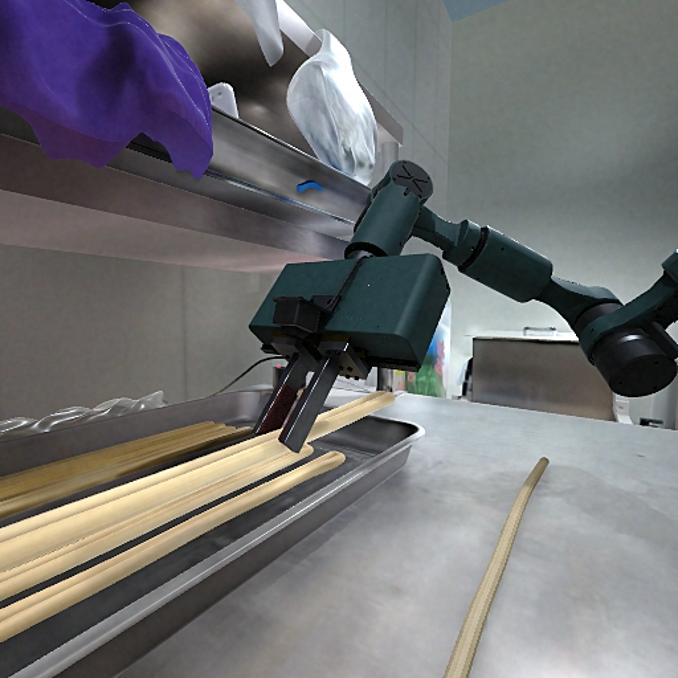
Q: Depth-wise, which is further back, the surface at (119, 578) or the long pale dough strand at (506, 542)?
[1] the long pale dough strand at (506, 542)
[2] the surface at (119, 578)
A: [1] the long pale dough strand at (506, 542)
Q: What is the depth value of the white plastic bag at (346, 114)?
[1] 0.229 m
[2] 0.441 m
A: [2] 0.441 m
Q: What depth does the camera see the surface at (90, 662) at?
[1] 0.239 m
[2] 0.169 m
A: [2] 0.169 m
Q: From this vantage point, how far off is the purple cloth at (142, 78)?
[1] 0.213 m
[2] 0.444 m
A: [1] 0.213 m
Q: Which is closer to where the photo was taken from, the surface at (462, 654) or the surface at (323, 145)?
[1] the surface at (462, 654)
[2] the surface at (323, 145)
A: [1] the surface at (462, 654)
